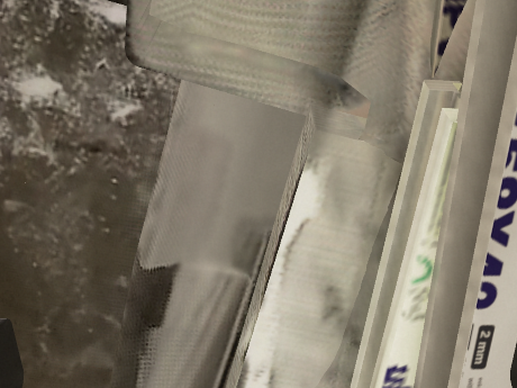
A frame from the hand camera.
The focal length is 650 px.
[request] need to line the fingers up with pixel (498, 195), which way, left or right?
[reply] right
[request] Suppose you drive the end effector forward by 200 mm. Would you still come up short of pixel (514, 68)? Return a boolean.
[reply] false
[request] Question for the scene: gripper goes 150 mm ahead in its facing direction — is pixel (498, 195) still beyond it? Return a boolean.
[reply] false
